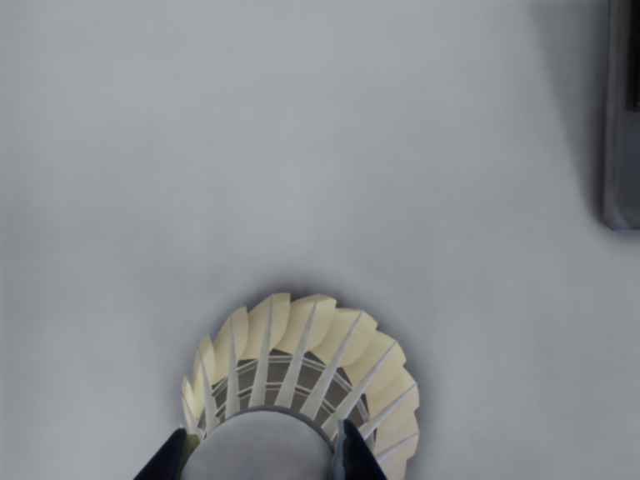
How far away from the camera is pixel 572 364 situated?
0.178 m

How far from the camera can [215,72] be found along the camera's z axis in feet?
0.644

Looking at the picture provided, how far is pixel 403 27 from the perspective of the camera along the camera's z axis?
0.646 feet

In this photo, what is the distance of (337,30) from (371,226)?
6.4cm

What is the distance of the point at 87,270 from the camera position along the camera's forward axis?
18.7cm

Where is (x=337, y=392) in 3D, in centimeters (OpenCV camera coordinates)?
(0.5, 4.4, 17.9)

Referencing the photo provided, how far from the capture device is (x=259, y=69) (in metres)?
0.196

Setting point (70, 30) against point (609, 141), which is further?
point (70, 30)

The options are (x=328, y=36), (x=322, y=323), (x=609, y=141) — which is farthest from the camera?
(x=328, y=36)

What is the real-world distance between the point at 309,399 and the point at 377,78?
11.4 cm

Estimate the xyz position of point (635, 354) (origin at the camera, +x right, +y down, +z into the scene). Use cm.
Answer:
(9.0, 3.3, 17.8)

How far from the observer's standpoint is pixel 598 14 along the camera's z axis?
0.195 m

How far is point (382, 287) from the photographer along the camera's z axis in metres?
0.183

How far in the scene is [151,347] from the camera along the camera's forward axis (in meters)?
0.183

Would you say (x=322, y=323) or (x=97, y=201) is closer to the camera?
(x=322, y=323)

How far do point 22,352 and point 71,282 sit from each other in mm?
24

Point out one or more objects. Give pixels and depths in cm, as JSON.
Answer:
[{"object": "shuttlecock", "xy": [391, 405], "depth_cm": 14.7}]

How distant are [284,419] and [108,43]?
0.489ft
